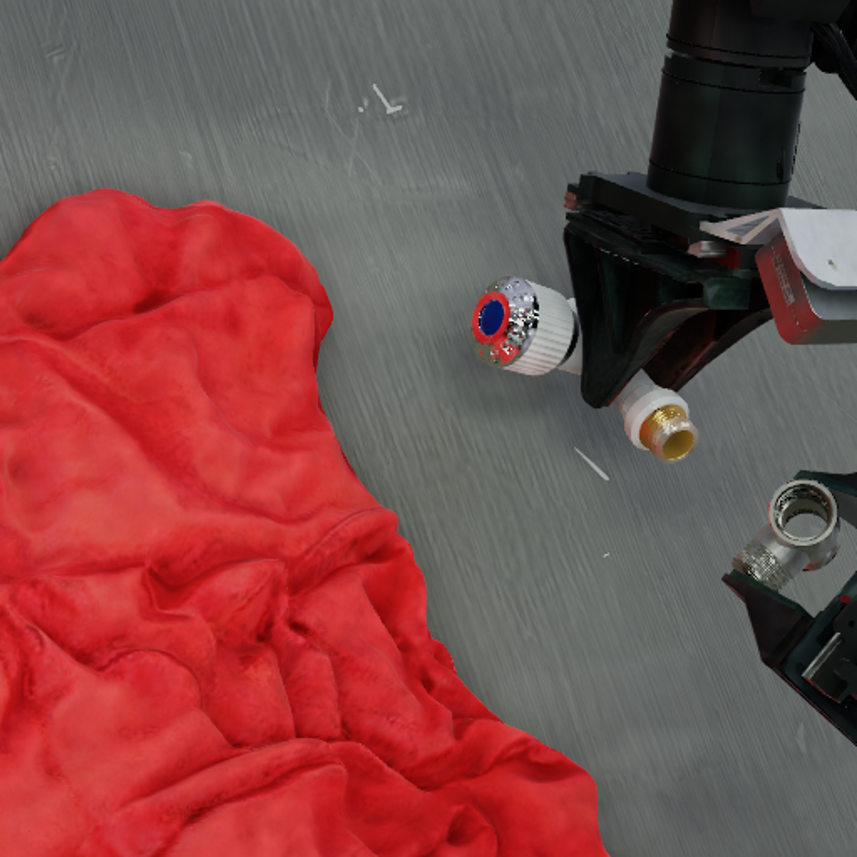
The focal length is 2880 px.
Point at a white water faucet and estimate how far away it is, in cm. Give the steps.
Location: (528, 327)
Opposite edges: (526, 279), (526, 374)
Size in pixels = 374 - 279 = 95 px
Physical size ≈ 4.0 cm
Depth = focal length * physical size / size in pixels = 2880 * 4.0 / 95 = 121.3 cm
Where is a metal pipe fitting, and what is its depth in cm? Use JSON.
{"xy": [774, 556], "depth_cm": 104.5}
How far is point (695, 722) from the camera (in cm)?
122.6
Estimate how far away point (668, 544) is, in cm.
126.5
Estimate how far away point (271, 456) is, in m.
1.14
